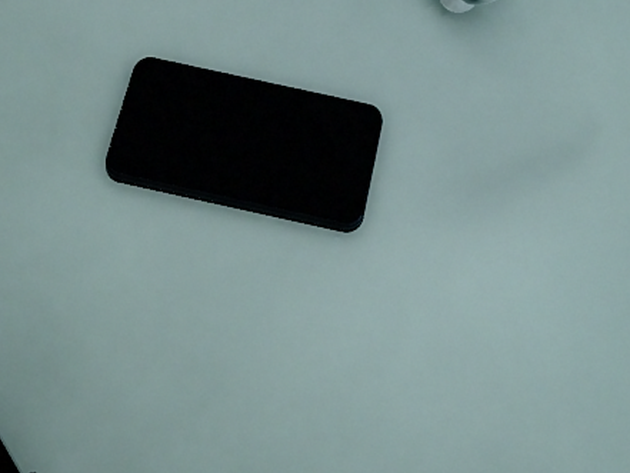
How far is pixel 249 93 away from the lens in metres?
0.61

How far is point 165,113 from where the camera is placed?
601mm

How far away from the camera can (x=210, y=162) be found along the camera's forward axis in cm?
59.3

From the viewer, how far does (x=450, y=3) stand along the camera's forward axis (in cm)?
63.7

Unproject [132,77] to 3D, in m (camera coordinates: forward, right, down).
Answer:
(0.607, -0.108, -0.094)

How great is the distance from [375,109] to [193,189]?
11.8cm

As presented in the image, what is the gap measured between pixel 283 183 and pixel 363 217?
0.164 feet

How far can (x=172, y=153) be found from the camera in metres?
0.59

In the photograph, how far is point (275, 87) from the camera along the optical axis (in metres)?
0.61

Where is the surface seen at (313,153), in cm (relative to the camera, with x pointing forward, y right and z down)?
(60.0, -0.1, -4.8)

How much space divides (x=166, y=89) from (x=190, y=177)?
0.192 ft

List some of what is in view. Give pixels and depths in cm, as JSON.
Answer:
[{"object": "black phone", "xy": [259, 142], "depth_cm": 60.0}]

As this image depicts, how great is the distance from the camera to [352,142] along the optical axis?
60.4 cm

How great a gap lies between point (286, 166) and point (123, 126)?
3.83 inches

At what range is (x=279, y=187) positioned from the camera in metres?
0.59
